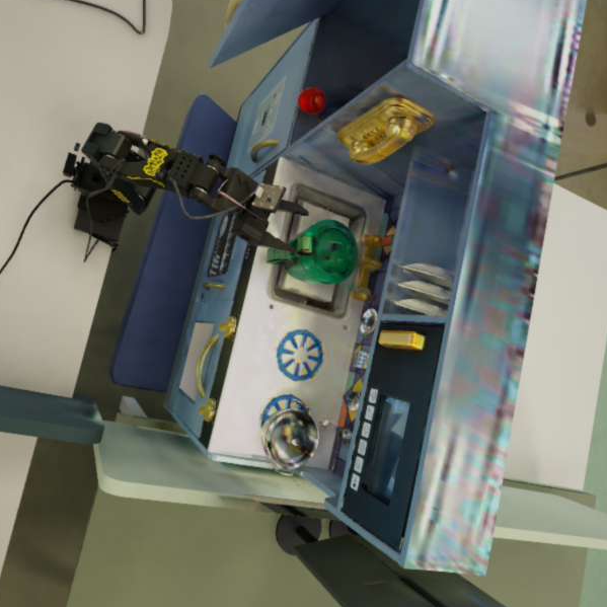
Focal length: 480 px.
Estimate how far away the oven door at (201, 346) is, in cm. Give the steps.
Physical span ≈ 25.4 cm
Opposite edges: (183, 423), (213, 301)
Apparent span = √((213 − 183)² + (423 − 301)²) = 126 px
Depth = focal length × physical span / apparent span = 480 × 25.4 / 126 = 96.8 cm
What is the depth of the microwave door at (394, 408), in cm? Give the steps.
Physical span ≈ 25.2 cm
Opposite edges: (370, 533), (411, 324)
Apparent span = √((411 − 370)² + (533 − 324)²) = 213 px
Depth = focal length × physical span / apparent span = 480 × 25.2 / 213 = 56.8 cm
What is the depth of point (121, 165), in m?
0.63
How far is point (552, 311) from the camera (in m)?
1.50
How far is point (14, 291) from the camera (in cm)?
81.6
